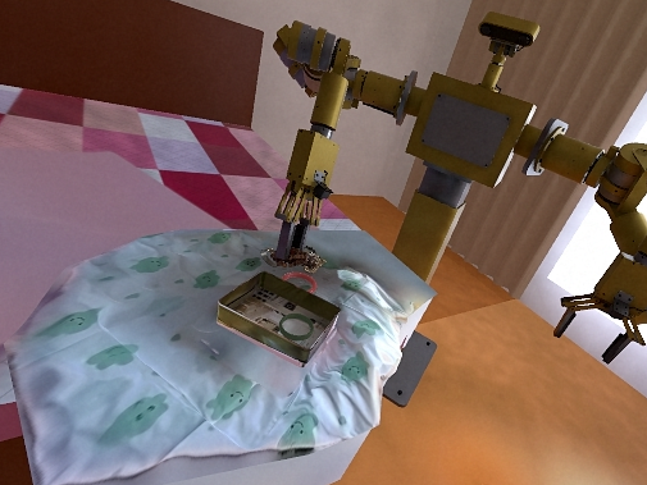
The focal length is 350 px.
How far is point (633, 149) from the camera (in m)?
0.856
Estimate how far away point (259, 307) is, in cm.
73.0
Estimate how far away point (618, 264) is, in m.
0.667
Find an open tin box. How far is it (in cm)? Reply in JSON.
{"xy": [273, 344], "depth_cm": 63.6}
